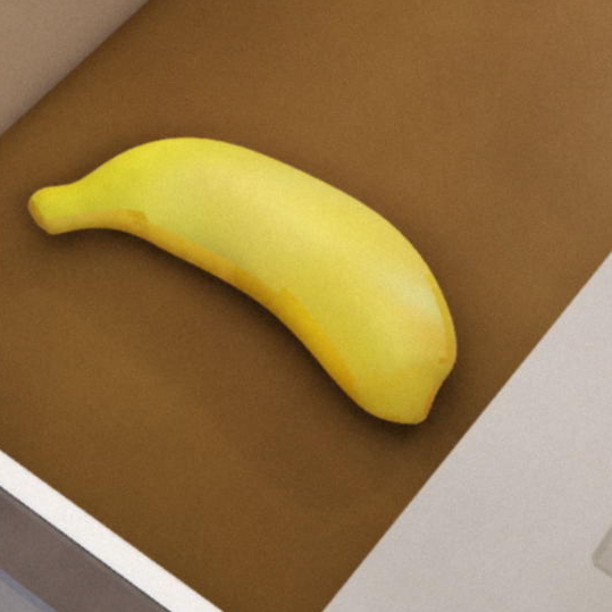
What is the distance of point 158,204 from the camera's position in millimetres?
295

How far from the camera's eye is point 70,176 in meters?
0.325

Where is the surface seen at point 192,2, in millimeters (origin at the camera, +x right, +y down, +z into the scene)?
(-29, -78, 355)

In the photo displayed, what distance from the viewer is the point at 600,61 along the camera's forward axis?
0.344 meters

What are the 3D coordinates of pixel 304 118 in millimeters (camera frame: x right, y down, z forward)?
(0, -45, 335)

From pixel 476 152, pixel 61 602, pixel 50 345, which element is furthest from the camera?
pixel 476 152

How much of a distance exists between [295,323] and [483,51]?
4.08 inches

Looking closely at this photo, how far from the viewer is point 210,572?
272mm

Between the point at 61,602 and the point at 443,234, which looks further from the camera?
the point at 443,234

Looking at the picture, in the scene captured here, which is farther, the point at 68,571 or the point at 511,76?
the point at 511,76

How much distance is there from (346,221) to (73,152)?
3.18 inches

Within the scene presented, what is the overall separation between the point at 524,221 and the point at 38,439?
0.394 ft

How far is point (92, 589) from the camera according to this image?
0.185m

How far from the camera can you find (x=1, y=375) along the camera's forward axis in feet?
0.972

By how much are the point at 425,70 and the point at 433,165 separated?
0.097 ft

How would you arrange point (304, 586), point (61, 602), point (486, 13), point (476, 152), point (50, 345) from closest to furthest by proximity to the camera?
point (61, 602) < point (304, 586) < point (50, 345) < point (476, 152) < point (486, 13)

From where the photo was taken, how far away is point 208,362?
298 millimetres

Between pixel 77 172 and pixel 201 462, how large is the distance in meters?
0.083

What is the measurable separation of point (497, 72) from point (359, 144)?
42mm

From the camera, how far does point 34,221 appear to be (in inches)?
12.52

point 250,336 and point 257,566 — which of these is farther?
point 250,336

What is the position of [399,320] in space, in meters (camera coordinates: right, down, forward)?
(0.018, 0.003, 0.272)

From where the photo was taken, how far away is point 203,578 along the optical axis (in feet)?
0.891
